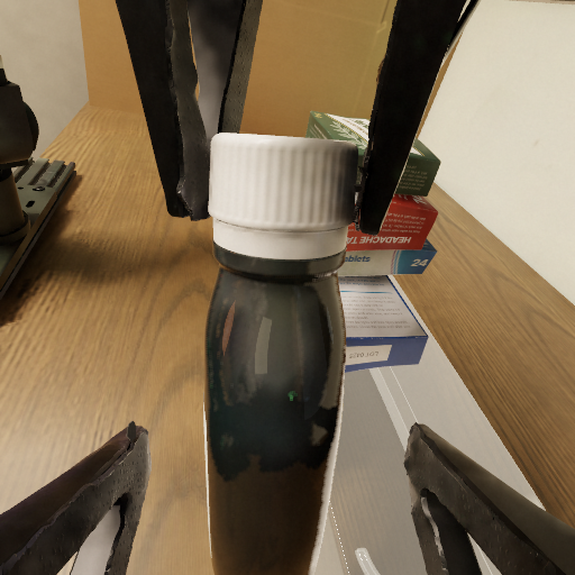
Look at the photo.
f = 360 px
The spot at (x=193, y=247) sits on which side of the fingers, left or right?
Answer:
left
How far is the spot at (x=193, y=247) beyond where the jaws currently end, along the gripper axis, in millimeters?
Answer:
370 millimeters
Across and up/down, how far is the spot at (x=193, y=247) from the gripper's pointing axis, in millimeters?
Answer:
111 millimeters to the left, then 50 millimeters down
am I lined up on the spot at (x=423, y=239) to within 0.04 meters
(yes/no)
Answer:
no
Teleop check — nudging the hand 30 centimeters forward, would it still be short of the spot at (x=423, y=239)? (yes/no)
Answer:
no
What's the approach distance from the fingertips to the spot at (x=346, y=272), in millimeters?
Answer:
152 millimeters
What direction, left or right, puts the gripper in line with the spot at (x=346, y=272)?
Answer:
right
